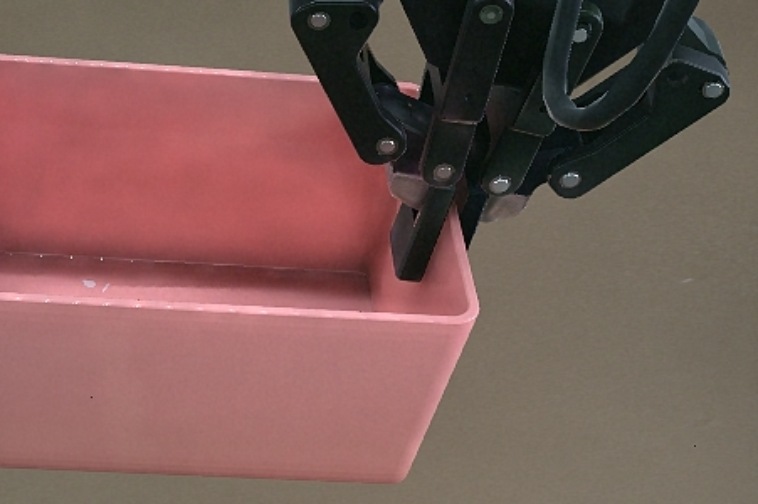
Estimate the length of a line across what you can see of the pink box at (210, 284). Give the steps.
Real size ≈ 12.3 cm
Edges: (202, 476), (220, 68)
Size in the image = √((220 − 202)² + (476 − 68)²) = 408 px
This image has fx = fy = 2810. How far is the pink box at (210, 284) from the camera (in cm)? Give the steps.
Depth = focal length × real size ÷ size in the image = 2810 × 12.3 ÷ 408 = 84.7 cm
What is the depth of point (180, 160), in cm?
84.4
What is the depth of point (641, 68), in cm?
53.1
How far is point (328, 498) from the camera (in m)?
1.055
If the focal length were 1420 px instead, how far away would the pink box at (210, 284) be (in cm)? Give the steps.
Depth = focal length × real size ÷ size in the image = 1420 × 12.3 ÷ 408 = 42.8 cm
